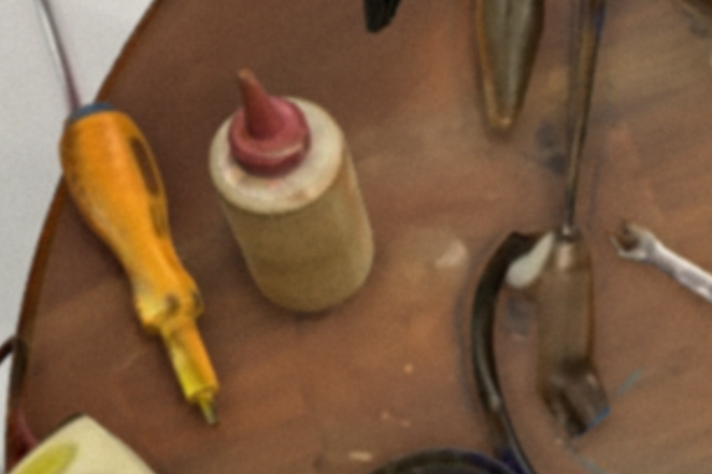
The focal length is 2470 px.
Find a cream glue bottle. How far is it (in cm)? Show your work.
Pixel: (312, 238)
Opposite edges: (230, 226), (358, 184)
Apparent size = √((358 − 230)² + (226 − 184)²) = 135 px
Physical size ≈ 4.2 cm
Distance = focal length × physical size / apparent size = 2470 × 4.2 / 135 = 76.8 cm
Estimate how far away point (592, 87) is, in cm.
83.3
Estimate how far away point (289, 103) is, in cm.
75.0
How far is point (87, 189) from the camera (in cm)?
82.4
